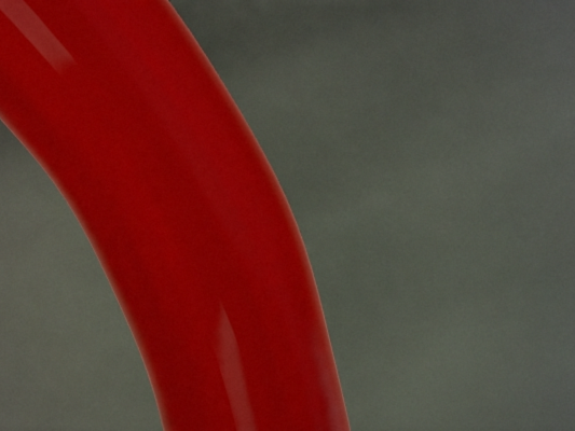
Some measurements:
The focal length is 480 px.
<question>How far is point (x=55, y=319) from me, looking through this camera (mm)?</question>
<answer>It's about 170 millimetres away.</answer>
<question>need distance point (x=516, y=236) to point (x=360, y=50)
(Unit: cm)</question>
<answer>9 centimetres or so.</answer>
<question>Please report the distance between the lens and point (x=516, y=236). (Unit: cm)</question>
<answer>18 centimetres, roughly.</answer>
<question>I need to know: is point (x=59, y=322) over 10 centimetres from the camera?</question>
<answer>Yes</answer>
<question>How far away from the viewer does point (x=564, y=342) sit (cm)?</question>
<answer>I'd estimate 18 centimetres.</answer>
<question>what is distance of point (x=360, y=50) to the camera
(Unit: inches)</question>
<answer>About 7 inches from the camera.</answer>
